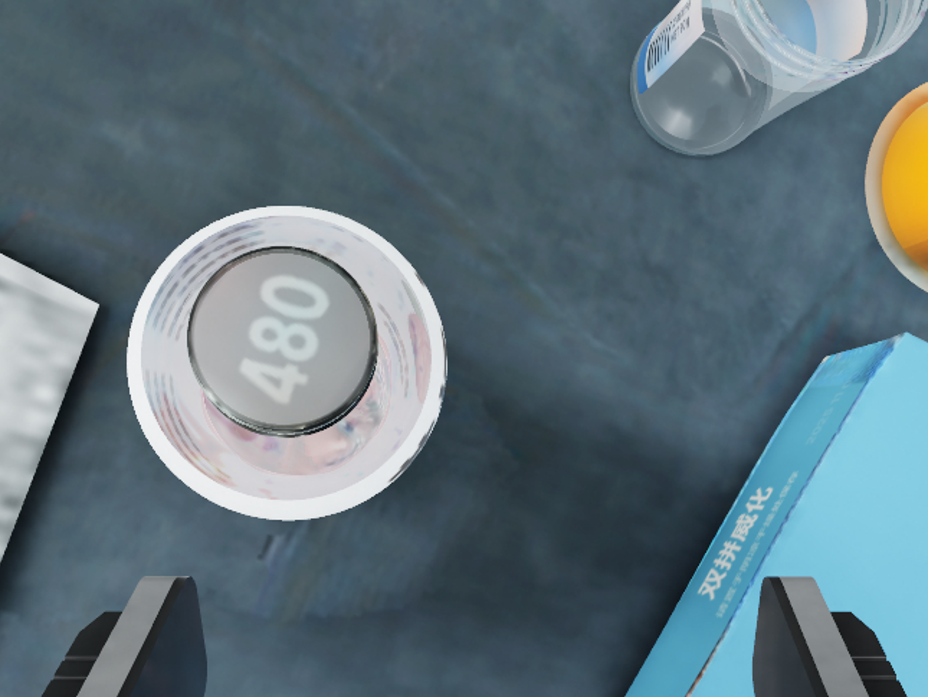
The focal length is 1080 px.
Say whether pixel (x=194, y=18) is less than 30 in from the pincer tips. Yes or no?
yes
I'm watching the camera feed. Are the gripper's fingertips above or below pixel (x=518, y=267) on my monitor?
below
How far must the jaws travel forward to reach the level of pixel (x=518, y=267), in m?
0.238
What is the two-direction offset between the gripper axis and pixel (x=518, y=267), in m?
0.009 right, 0.019 down
